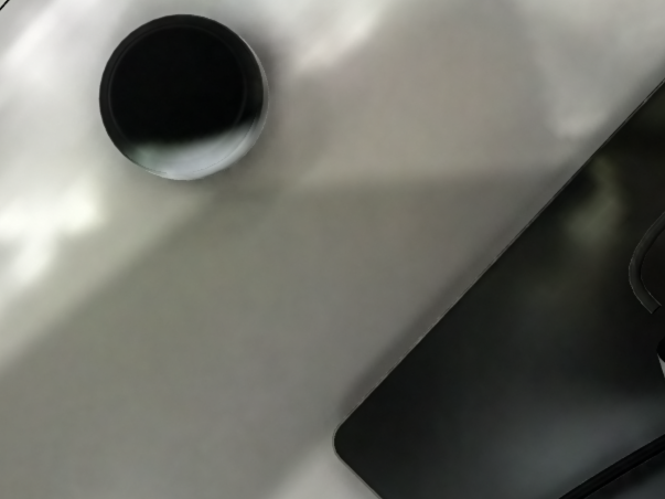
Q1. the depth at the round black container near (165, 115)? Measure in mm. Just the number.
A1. 679

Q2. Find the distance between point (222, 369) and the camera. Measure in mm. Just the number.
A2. 692

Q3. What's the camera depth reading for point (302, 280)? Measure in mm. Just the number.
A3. 689

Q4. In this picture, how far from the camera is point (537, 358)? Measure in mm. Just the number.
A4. 656

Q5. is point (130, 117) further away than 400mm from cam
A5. Yep.

